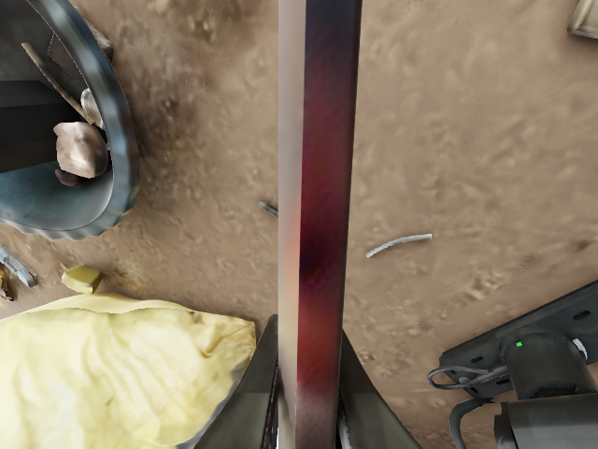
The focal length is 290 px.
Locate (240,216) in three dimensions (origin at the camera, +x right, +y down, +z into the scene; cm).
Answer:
(-7.5, -1.0, 37.7)

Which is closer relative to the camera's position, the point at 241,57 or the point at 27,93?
the point at 241,57

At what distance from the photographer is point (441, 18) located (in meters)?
0.220

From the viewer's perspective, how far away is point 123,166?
293mm

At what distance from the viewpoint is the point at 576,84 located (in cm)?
20.8

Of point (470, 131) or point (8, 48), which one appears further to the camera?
point (8, 48)

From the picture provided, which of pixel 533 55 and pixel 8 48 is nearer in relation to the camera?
pixel 533 55

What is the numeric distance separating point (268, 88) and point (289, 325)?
0.283 m

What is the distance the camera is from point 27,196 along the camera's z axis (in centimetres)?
39.0

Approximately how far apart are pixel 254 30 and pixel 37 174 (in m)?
0.362

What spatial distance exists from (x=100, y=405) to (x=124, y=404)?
0.026 meters

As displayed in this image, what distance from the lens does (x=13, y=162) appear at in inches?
12.56

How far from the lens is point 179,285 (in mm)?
488

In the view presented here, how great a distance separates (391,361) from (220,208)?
1.025ft

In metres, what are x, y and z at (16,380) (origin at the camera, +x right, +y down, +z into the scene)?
(-0.316, 0.175, 0.330)

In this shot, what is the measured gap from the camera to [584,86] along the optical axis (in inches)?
8.16

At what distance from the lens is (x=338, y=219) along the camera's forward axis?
0.156 feet
